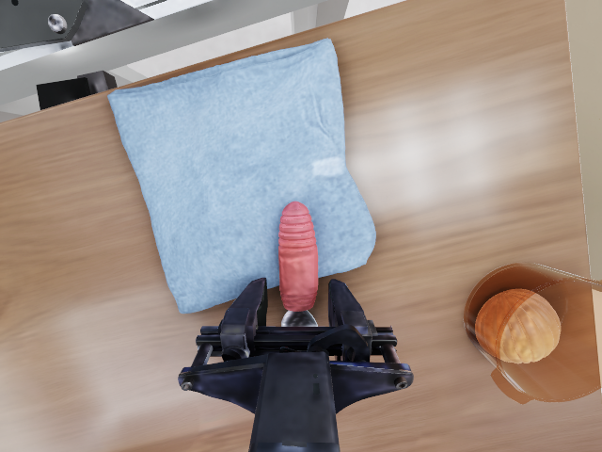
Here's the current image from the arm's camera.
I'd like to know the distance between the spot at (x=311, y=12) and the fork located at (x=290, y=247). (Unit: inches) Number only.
14.2
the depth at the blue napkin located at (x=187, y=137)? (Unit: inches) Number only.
6.6
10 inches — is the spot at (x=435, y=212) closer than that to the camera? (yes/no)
yes
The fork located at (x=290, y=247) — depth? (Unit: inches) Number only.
6.4
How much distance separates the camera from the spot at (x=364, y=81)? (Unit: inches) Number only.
6.8
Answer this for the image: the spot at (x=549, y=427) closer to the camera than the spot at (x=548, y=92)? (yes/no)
no
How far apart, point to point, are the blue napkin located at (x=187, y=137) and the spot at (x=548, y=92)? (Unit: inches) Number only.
9.4
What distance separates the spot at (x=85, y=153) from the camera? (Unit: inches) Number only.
7.1
